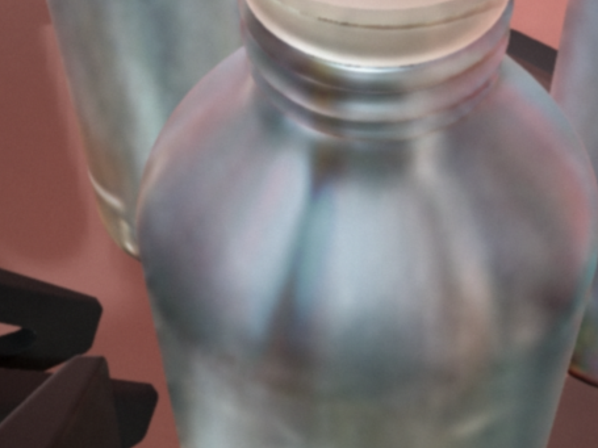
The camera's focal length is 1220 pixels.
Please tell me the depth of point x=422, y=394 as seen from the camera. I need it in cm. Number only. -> 15.5
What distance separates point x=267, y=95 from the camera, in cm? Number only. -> 14.6
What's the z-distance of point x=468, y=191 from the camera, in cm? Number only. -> 15.0
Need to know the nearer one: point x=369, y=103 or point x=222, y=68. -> point x=369, y=103
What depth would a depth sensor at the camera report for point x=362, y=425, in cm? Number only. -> 16.0
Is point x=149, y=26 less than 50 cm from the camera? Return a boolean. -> True
